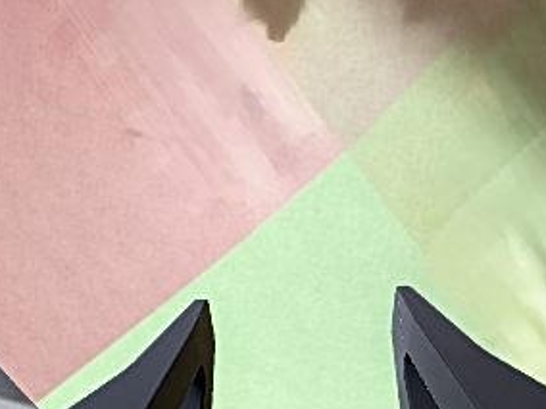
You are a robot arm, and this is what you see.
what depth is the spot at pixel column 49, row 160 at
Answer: approx. 183 millimeters
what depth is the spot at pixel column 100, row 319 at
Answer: approx. 195 millimeters
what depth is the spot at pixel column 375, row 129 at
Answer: approx. 176 millimeters
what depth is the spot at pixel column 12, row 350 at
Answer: approx. 201 millimeters
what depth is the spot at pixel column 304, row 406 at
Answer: approx. 199 millimeters
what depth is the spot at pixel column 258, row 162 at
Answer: approx. 180 millimeters
